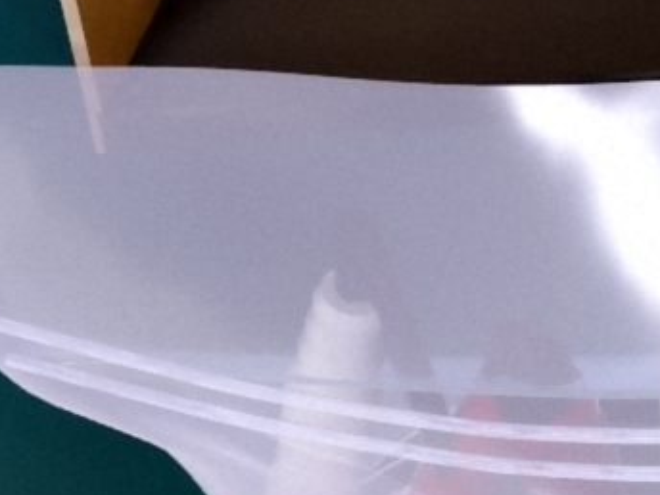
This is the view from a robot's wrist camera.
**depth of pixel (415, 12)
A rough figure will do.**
13 centimetres

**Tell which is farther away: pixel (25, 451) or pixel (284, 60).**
pixel (25, 451)

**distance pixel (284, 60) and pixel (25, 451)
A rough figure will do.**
9 centimetres

